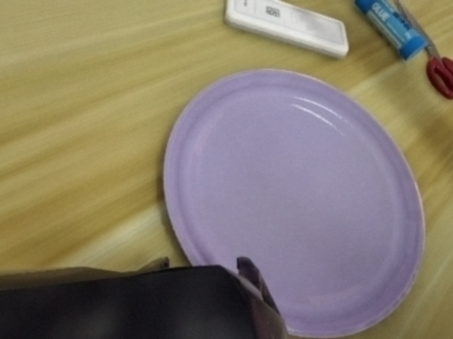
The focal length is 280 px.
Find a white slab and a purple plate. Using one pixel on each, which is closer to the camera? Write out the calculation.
White slab: pixel (281, 28), depth ≈ 26.8 cm
Purple plate: pixel (361, 218), depth ≈ 21.6 cm
Depths: 21.6 < 26.8
Answer: purple plate
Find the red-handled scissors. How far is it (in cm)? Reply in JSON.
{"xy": [450, 77], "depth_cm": 33.0}
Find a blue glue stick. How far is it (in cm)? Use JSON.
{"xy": [392, 31], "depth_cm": 32.2}
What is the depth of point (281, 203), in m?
0.20
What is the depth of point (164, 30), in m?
0.24
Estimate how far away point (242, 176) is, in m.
0.20
